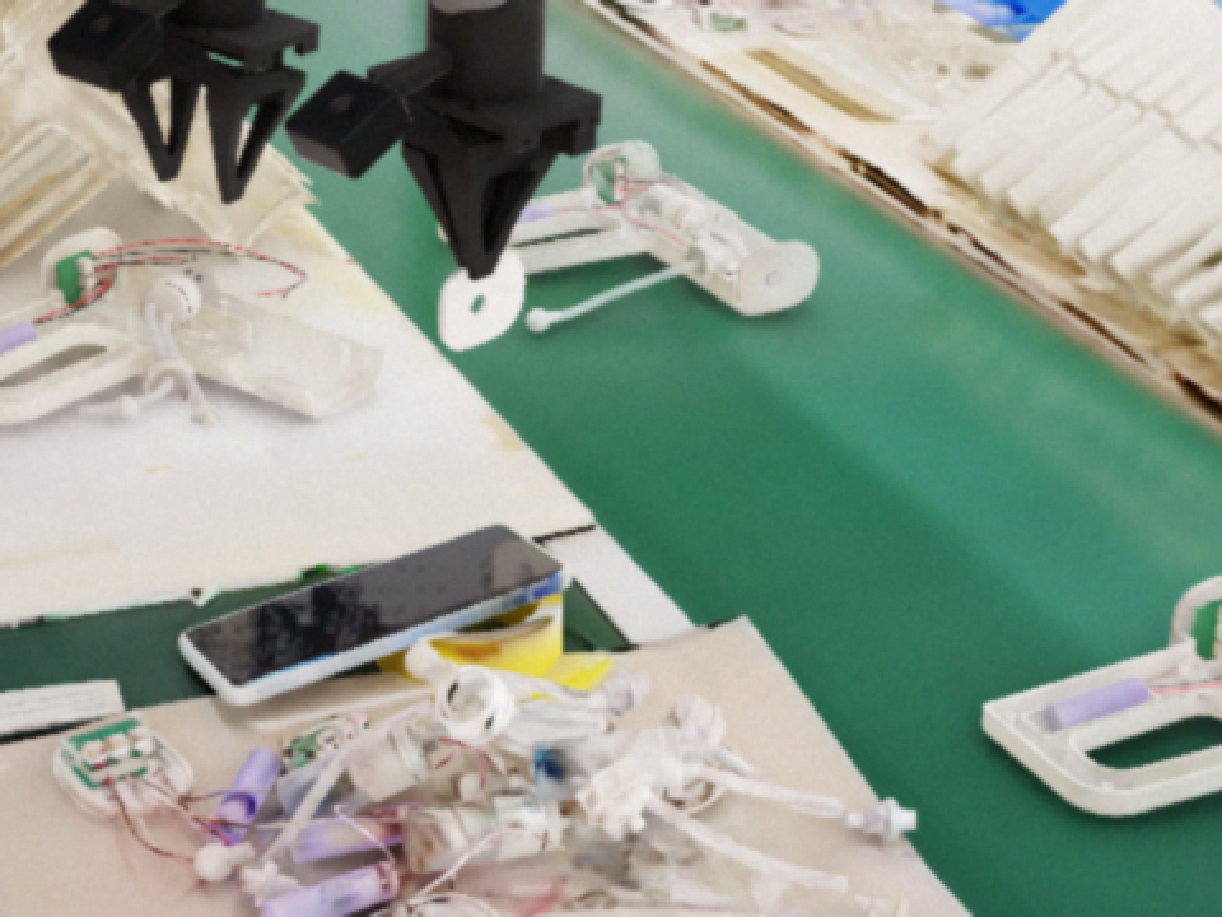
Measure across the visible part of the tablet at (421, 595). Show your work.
Actual size ≈ 16.7 cm
Edges: (201, 672), (549, 552)
Apparent size = sqrt((549 - 201)^2 + (672 - 552)^2) = 368 px
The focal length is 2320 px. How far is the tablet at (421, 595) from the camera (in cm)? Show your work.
Distance from the camera = focal length * actual size / apparent size = 2320 * 16.7 / 368 = 105.3 cm
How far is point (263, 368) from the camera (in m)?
1.30
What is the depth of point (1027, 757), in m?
1.05
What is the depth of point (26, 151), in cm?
150.3
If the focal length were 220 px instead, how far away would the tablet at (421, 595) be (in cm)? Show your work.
Distance from the camera = focal length * actual size / apparent size = 220 * 16.7 / 368 = 10.0 cm
